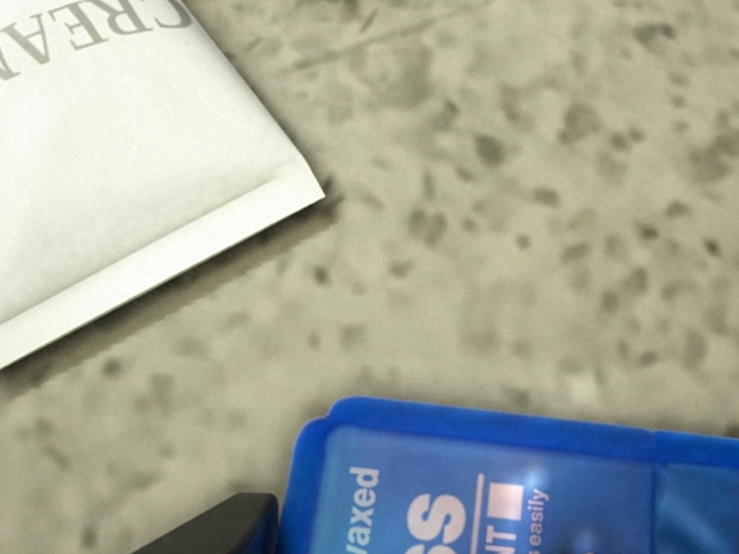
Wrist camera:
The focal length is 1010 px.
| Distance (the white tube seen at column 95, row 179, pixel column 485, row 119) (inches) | 2 |
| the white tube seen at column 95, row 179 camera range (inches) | 5 |
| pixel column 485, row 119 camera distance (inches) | 5 |
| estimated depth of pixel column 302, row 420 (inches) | 5 |
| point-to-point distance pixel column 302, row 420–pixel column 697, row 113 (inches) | 3 |
